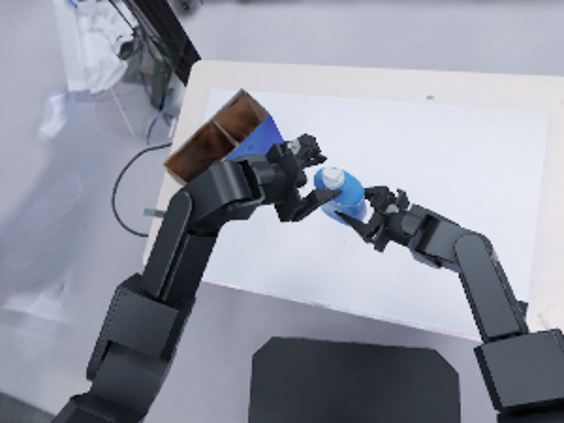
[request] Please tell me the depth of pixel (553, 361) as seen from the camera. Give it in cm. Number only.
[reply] 52.4
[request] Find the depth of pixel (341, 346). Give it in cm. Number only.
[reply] 132.1
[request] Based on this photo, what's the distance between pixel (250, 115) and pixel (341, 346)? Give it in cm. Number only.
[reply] 74.0
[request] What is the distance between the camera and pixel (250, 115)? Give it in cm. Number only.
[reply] 106.2
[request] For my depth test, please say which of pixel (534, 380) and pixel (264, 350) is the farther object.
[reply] pixel (264, 350)
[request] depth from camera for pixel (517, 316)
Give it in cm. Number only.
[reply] 57.5
